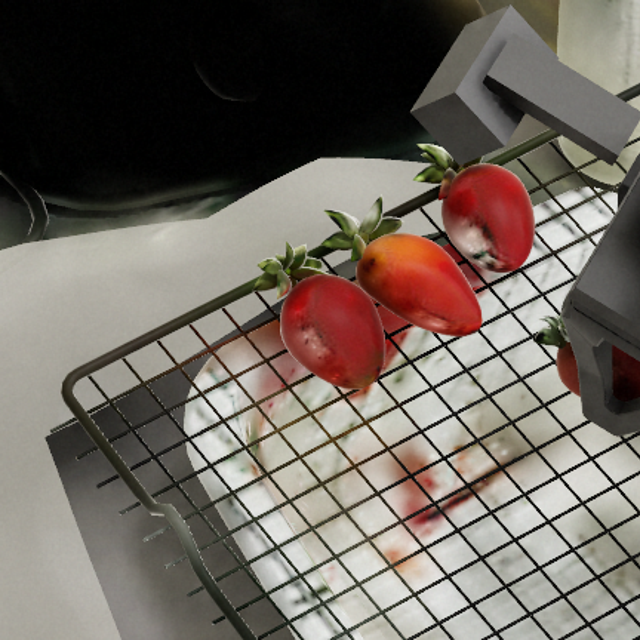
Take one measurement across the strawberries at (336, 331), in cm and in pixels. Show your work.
True size ≈ 5.8 cm
Edges: (263, 259), (379, 374)
Size in the image = sqrt((379 - 263)^2 + (374 - 259)^2) = 163 px
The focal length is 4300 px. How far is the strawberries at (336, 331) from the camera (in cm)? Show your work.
Distance from the camera = focal length * true size / size in the image = 4300 * 5.8 / 163 = 153.0 cm
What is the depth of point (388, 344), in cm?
150.7
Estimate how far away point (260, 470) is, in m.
1.50
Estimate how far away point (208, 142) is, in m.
1.61
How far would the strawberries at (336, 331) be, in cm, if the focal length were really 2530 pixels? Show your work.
Distance from the camera = focal length * true size / size in the image = 2530 * 5.8 / 163 = 90.0 cm
